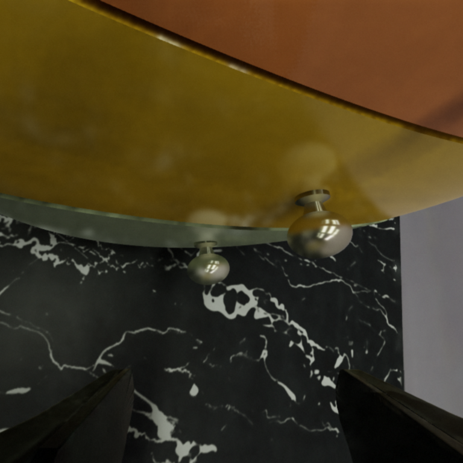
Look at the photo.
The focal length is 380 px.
Straight-line range from the fingertips to the surface at column 12, row 136: 7.8 cm.
Right now, the surface at column 130, row 137 is 6.3 cm from the gripper tips.
For the fingertips to be even with the surface at column 29, row 113, the arm must advance 1.6 cm.
The off-center distance of the surface at column 29, row 113 from the gripper centerline is 4.5 cm left.
